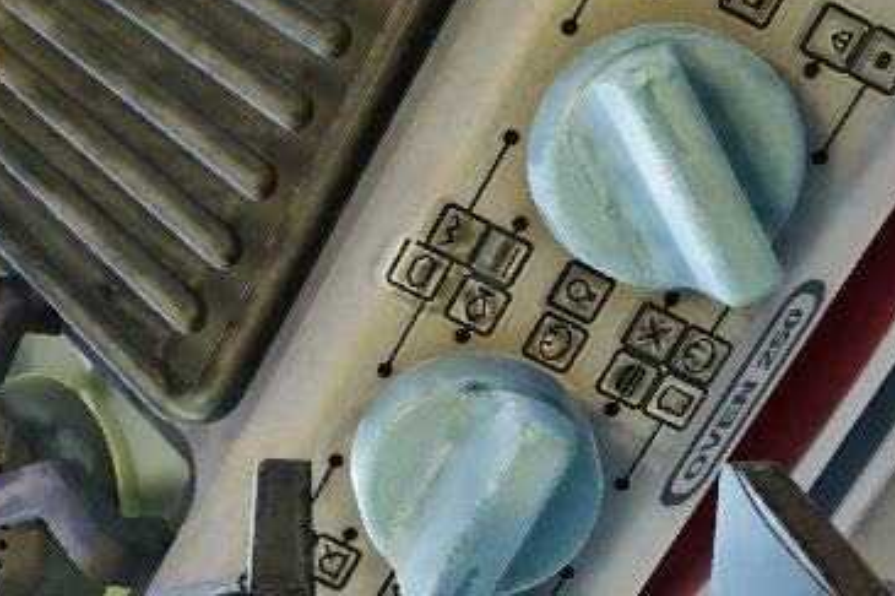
Say whether point 167,452 is less than 7.2 centimeters from the pincer tips.
[A] No
[B] Yes
[A] No
Say whether the arm needs to shift left or right to align with point 322,481.
[A] right
[B] left
[B] left
If the end effector travels 10 centimeters straight along where it's pointed, does it stop short of point 322,481?
[A] No
[B] Yes
[A] No
